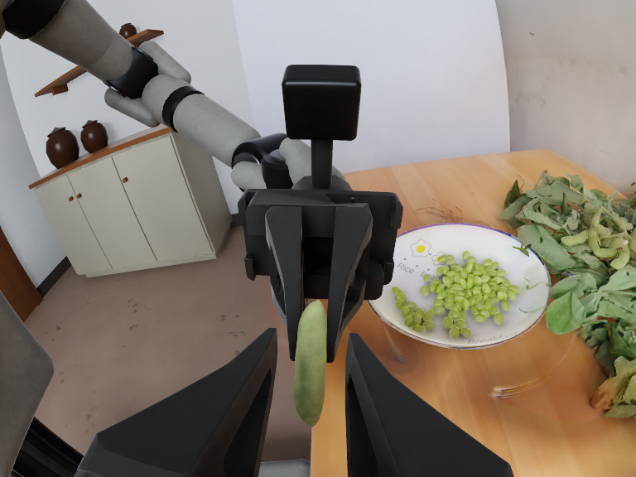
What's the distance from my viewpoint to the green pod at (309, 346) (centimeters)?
12.5 cm.
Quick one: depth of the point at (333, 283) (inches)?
5.7 in.
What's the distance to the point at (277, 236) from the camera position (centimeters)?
16.3 cm.
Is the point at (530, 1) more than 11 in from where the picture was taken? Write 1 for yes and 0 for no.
1
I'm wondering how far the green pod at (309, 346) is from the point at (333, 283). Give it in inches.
1.3 in.
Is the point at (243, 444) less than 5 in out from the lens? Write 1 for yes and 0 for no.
1
